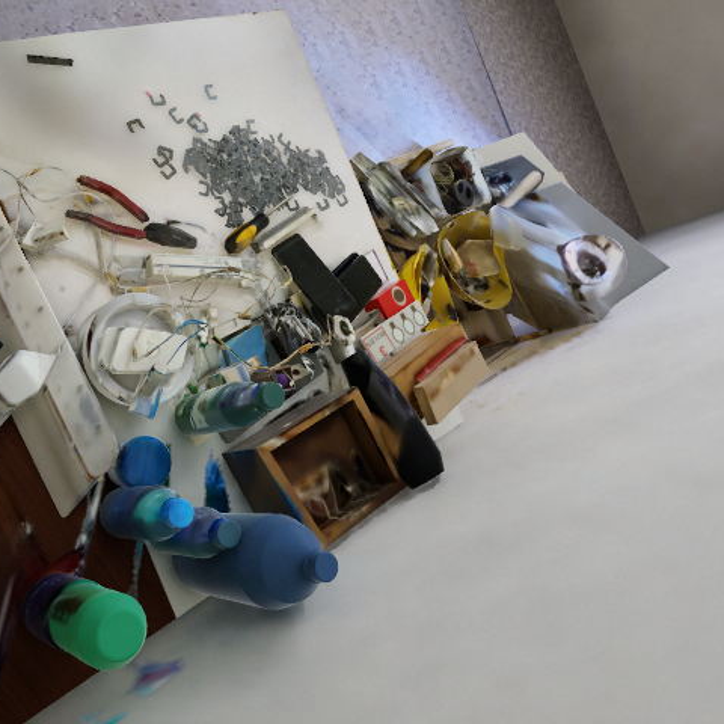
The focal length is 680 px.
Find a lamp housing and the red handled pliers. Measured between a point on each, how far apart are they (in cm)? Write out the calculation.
Lamp housing: at (584, 266), depth ~ 166.8 cm
Red handled pliers: at (156, 236), depth ~ 100.4 cm
Gap across the image ~ 94.2 cm
Depth gap = 166.8 - 100.4 = 66.4 cm
Distance = sqrt(gap across the image**2 + depth gap**2) = sqrt(94.2**2 + 66.4**2) = 115.3 cm
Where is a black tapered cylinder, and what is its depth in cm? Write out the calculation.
Position in the image: (418, 453)
Edge pixels: (357, 351), (430, 482)
Apparent size = sqrt((430 - 357)**2 + (482 - 351)**2) = 150 px
Real size ~ 22.8 cm
Depth = focal length * real size / apparent size = 680 * 22.8 / 150 = 103.4 cm
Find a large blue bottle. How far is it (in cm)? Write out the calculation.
Position in the image: (270, 543)
Edge pixels: (252, 606), (258, 512)
Apparent size = sqrt((258 - 252)**2 + (606 - 512)**2) = 94 px
Real size ~ 10.6 cm
Depth = focal length * real size / apparent size = 680 * 10.6 / 94 = 76.7 cm
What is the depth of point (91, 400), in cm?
87.0
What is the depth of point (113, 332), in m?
0.891
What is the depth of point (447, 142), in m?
1.620
